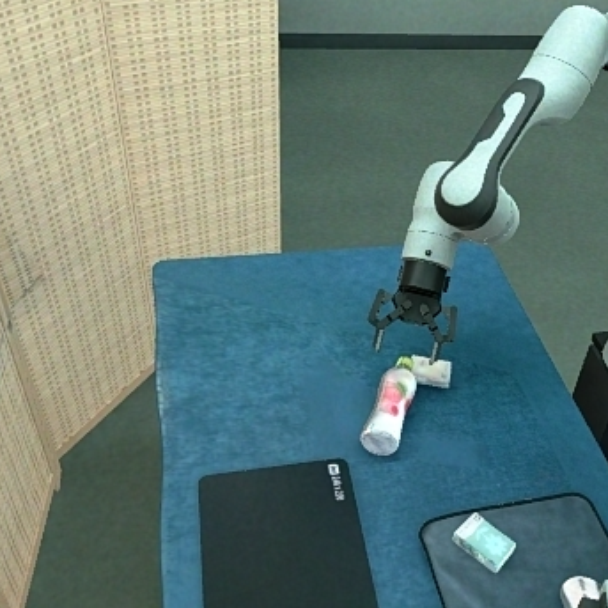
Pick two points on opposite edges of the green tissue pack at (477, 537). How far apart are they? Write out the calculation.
Real size ≈ 8.5 cm
Opposite edges: (461, 524), (506, 559)
Size in the image = √((506 - 461)² + (559 - 524)²) = 57 px
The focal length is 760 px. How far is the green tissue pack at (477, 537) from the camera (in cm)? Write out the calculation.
Depth = focal length × real size / size in the image = 760 × 8.5 / 57 = 113.3 cm
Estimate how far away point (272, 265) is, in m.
1.648
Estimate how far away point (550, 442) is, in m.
1.342
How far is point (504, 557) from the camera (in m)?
1.126
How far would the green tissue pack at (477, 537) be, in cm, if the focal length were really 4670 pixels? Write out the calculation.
Depth = focal length × real size / size in the image = 4670 × 8.5 / 57 = 696.4 cm
